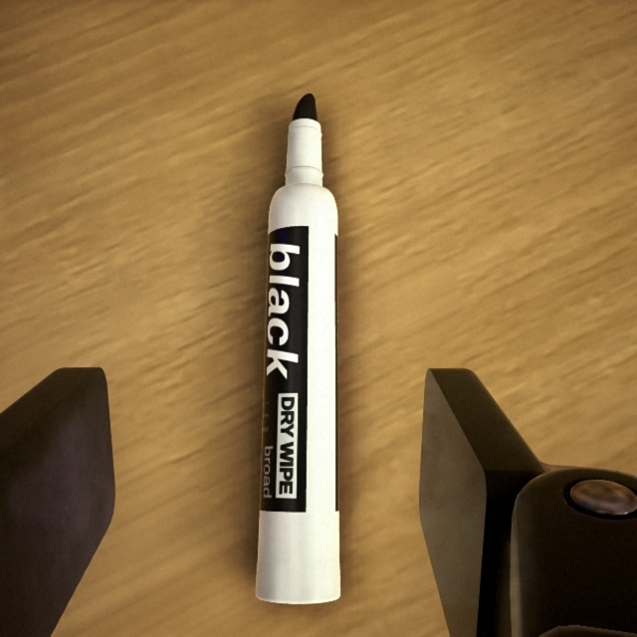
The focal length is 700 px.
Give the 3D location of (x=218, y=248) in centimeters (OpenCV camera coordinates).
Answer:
(-2.5, -1.8, 17.8)

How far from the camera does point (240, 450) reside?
0.167m

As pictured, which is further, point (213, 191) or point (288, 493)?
point (213, 191)

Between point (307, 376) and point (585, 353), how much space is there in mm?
71

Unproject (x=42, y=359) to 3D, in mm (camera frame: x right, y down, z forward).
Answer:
(-68, 10, 172)

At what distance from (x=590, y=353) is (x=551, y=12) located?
0.311 ft

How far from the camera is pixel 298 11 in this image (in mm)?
192

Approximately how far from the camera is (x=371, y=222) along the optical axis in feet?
0.588

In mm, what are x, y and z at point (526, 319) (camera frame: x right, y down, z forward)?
(52, 0, 174)

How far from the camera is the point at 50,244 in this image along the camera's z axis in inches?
7.02

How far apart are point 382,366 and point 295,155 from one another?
56mm

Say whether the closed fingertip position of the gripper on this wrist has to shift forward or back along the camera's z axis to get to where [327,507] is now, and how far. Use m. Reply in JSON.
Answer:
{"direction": "forward", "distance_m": 0.052}

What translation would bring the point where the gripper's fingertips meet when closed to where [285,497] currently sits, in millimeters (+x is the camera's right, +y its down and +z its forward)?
(0, 22, 50)

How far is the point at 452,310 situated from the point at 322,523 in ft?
0.203

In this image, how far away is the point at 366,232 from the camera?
179 mm

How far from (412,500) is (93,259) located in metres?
0.099

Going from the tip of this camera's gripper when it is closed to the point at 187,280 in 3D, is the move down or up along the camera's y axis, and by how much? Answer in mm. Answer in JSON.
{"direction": "up", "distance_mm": 26}

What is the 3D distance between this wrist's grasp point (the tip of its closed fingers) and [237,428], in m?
0.073

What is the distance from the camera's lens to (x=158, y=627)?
0.159 meters

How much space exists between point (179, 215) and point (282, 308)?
0.140 ft

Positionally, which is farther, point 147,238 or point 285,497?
point 147,238

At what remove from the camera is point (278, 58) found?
7.45 inches

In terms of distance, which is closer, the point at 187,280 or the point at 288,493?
the point at 288,493

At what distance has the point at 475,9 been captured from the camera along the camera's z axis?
0.192 meters

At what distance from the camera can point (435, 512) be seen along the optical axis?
8.3 cm
